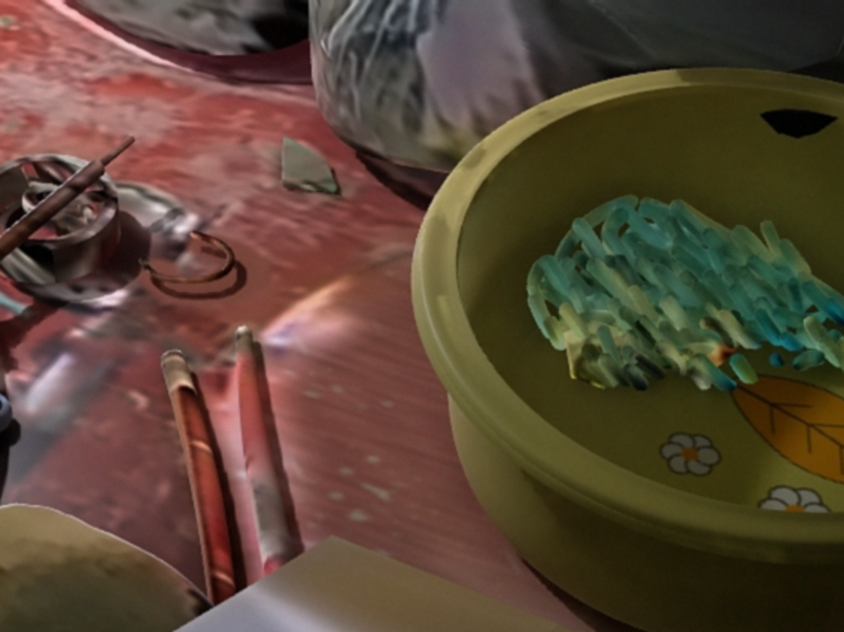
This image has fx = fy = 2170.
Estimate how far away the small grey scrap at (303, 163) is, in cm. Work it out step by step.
True size ≈ 1.9 cm
Opposite edges: (282, 162), (329, 166)
Size in the image = √((329 - 282)² + (166 - 162)²) = 47 px
Distance = focal length · true size / size in the image = 2170 · 1.9 / 47 = 87.7 cm
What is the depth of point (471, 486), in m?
0.734
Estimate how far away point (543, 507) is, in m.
0.688
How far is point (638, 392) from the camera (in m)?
0.779
